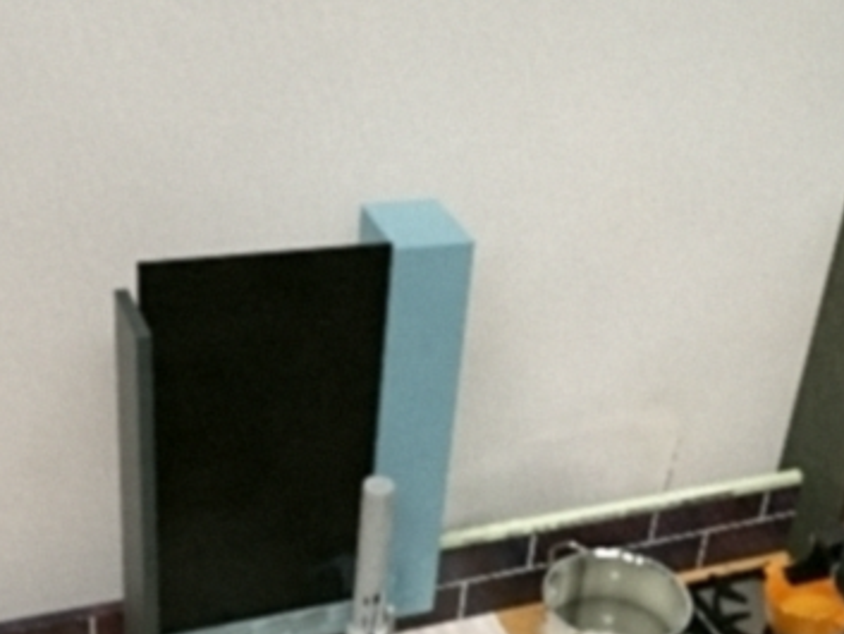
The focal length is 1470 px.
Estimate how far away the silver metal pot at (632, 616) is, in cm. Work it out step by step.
Real size ≈ 13.4 cm
Opposite edges: (545, 612), (688, 620)
Size in pixels = √((688 − 545)² + (620 − 612)²) = 143 px
Distance = focal length × real size ÷ size in pixels = 1470 × 13.4 ÷ 143 = 137.7 cm
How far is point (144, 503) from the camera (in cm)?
112.8
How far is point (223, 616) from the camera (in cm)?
128.9
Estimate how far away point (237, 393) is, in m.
1.174
